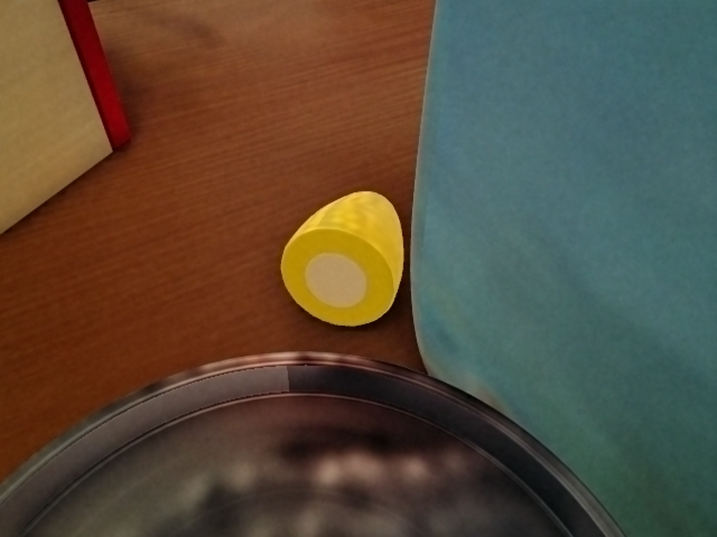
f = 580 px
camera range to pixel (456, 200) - 80 mm
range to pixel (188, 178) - 194 mm
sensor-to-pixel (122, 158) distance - 200 mm
